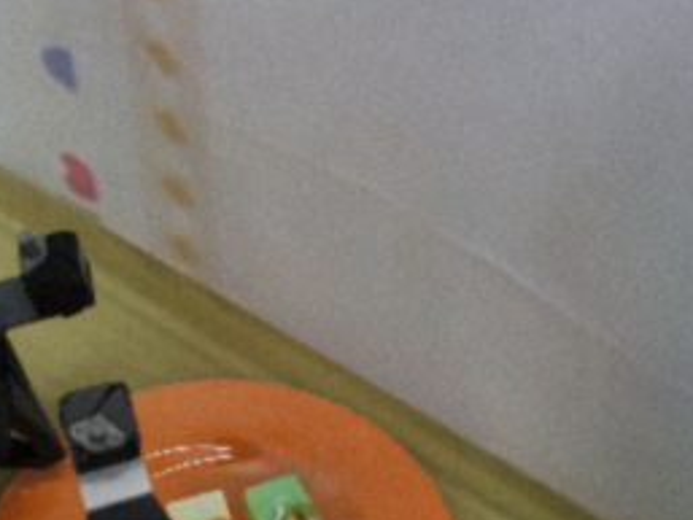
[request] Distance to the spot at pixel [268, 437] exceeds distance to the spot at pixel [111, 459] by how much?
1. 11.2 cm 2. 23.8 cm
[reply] 2. 23.8 cm
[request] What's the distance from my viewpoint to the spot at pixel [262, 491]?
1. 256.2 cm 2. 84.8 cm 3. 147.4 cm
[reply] 2. 84.8 cm
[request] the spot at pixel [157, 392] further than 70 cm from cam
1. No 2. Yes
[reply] 2. Yes
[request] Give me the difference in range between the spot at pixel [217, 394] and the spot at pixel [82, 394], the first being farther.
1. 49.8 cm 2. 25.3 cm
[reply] 2. 25.3 cm
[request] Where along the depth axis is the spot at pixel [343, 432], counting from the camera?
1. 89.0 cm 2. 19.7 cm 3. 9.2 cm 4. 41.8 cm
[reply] 1. 89.0 cm
